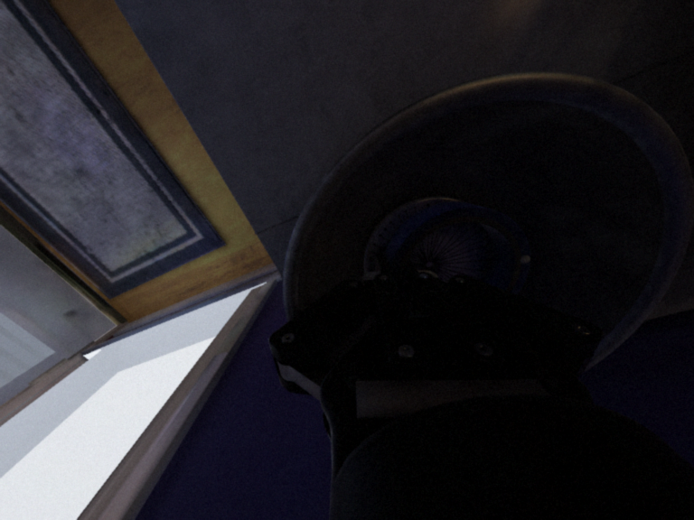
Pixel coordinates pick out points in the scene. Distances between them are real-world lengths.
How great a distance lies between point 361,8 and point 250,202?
13.7 centimetres

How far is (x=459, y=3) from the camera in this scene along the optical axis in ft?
0.390

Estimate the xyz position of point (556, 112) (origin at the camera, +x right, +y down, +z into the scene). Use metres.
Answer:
(0.084, -0.059, 0.085)

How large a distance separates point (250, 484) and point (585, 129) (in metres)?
0.421

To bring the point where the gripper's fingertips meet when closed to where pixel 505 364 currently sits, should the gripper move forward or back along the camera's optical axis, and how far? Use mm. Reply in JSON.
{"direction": "back", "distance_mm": 97}

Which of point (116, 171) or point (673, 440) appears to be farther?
point (116, 171)

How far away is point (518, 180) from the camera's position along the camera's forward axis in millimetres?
134

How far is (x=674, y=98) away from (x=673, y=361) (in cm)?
22.7

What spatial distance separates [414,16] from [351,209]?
0.113 m

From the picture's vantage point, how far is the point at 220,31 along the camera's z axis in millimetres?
125

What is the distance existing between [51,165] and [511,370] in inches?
59.88

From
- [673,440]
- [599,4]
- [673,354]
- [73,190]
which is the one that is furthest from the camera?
[73,190]

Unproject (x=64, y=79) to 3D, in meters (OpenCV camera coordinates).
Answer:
(-0.974, -0.622, 0.734)

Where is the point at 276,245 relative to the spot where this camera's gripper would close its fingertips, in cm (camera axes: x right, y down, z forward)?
(-9.5, -1.6, 1.2)

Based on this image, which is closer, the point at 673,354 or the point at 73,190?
the point at 673,354

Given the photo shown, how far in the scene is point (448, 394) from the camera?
62 mm

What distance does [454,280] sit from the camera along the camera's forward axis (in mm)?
118

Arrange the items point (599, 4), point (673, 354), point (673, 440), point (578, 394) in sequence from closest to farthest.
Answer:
point (578, 394), point (599, 4), point (673, 440), point (673, 354)

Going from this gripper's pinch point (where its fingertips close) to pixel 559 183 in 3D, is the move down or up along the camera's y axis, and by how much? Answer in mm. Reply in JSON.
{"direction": "up", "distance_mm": 47}

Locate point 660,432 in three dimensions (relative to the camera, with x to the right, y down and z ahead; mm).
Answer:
(245, 135, 167)

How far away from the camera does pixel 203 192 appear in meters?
0.896

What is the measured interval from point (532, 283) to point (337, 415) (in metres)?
0.177

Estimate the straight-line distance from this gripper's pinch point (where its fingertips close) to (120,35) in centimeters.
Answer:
118.0

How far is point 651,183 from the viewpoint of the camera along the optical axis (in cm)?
9.2

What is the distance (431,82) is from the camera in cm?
13.4

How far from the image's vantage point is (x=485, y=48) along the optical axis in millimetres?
127

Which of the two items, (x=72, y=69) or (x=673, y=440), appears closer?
(x=673, y=440)
